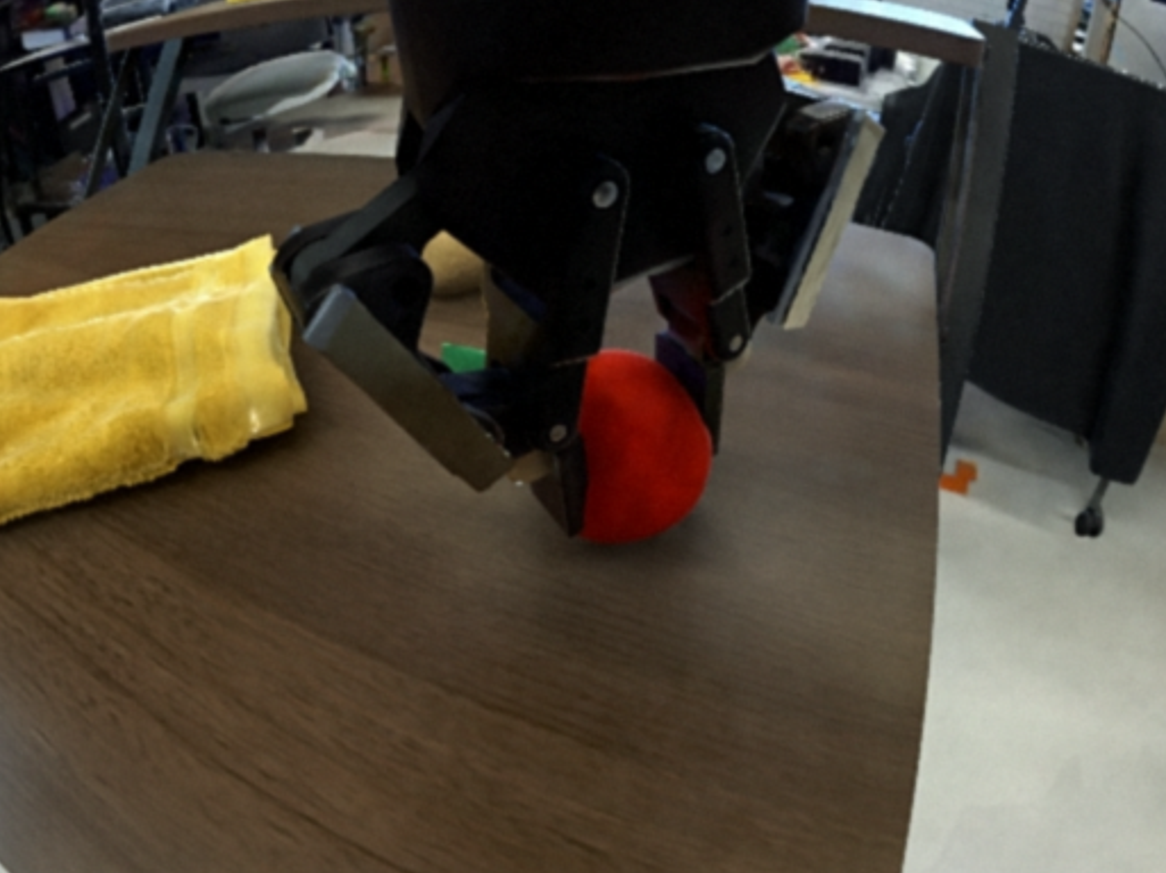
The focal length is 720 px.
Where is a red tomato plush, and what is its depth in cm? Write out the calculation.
Position in the image: (660, 485)
Opposite edges: (644, 354), (644, 538)
Size in the image = 538 - 354 = 184 px
Actual size ≈ 5.0 cm
Distance from the camera = focal length · actual size / size in the image = 720 · 5.0 / 184 = 19.6 cm
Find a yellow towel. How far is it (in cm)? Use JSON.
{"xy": [80, 394], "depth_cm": 23.7}
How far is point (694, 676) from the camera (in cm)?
17.6
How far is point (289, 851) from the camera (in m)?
0.137
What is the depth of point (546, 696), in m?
0.171
